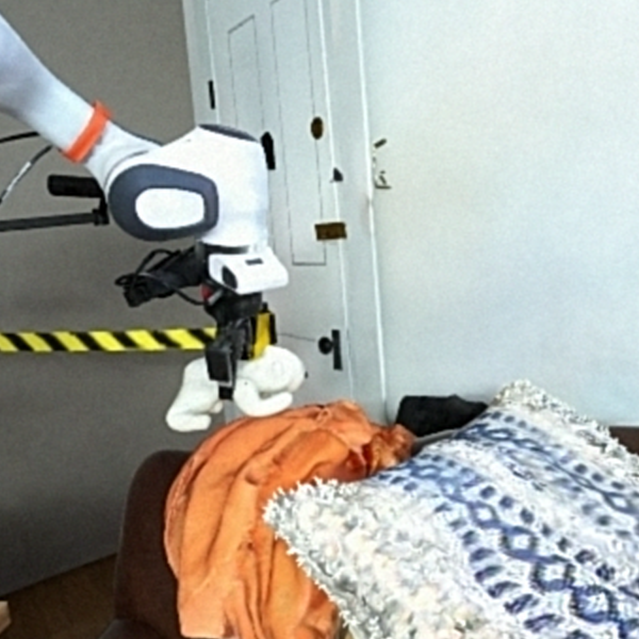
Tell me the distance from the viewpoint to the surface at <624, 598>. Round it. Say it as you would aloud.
fifty-two centimetres

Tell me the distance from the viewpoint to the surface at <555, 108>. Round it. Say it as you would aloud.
one hundred five centimetres

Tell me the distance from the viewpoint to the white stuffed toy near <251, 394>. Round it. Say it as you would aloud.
eighty-two centimetres

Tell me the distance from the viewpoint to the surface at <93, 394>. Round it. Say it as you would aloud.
two hundred thirty-nine centimetres

